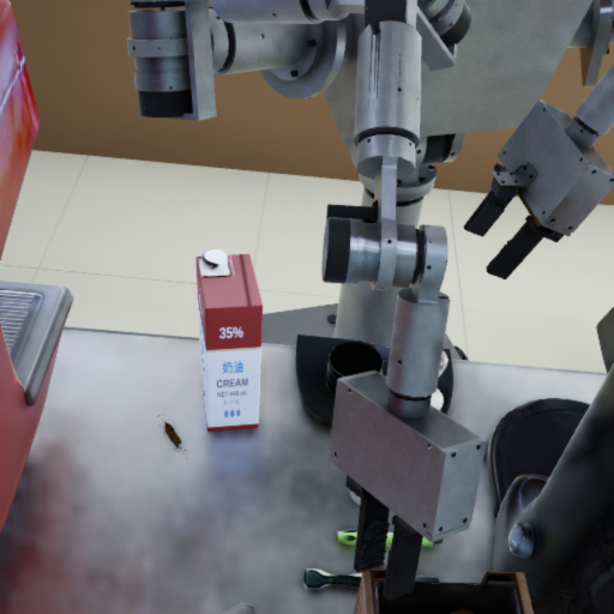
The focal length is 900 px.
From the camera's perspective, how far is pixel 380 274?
0.68 m

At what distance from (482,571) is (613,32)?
752 millimetres

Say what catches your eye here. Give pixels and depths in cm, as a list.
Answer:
- red white cream carton (241,331): 99.5 cm

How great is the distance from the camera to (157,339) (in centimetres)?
120.6

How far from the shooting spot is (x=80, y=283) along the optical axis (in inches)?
97.79

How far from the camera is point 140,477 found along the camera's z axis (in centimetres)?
103.6

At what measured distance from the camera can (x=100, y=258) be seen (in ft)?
8.44

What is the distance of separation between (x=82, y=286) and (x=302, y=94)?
1476mm

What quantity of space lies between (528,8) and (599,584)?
697 millimetres

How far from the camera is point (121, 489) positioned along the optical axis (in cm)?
102.1

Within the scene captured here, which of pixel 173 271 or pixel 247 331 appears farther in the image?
pixel 173 271

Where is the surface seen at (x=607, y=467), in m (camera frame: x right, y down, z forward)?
(0.258, 0.138, 0.770)

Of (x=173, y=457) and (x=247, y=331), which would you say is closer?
(x=247, y=331)

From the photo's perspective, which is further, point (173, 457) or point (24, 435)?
point (173, 457)

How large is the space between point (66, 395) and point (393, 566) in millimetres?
525

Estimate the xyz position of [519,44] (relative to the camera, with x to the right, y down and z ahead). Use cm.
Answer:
(27.9, -34.3, 117.3)

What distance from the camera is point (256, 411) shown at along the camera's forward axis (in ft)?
3.55

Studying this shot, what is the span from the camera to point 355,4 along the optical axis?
843 mm
